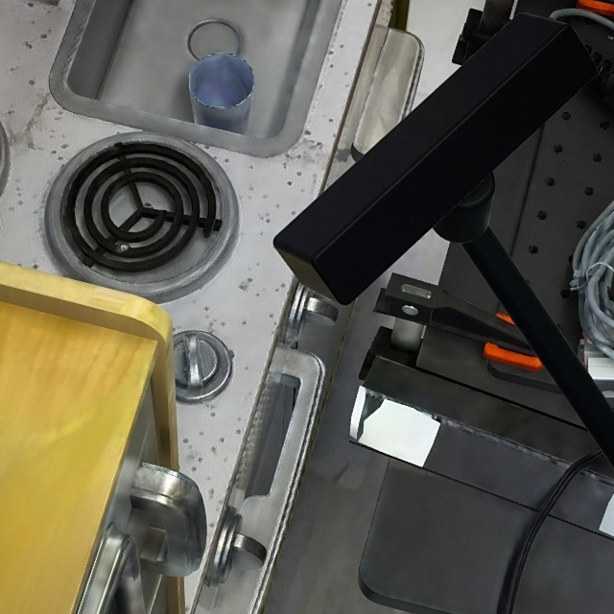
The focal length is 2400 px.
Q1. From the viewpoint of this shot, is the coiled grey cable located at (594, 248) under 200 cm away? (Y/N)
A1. Y

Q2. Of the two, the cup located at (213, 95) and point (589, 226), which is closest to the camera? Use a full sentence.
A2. Between the cup located at (213, 95) and point (589, 226), the one more in the foreground is point (589, 226).

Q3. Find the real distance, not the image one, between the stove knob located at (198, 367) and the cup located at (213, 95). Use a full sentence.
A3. The stove knob located at (198, 367) and the cup located at (213, 95) sit about 26 cm from each other.

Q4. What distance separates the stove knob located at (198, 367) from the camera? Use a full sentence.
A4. From the viewpoint of this photo, the stove knob located at (198, 367) is 159 cm away.

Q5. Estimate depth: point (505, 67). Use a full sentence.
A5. Looking through the camera, point (505, 67) is about 105 cm away.

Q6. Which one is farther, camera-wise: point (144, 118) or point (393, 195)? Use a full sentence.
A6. Comparing how far point (144, 118) and point (393, 195) are from the camera, the farther is point (144, 118).

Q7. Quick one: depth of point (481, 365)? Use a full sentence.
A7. In this image, the depth of point (481, 365) is roughly 146 cm.

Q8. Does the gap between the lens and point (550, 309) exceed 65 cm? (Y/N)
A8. Y

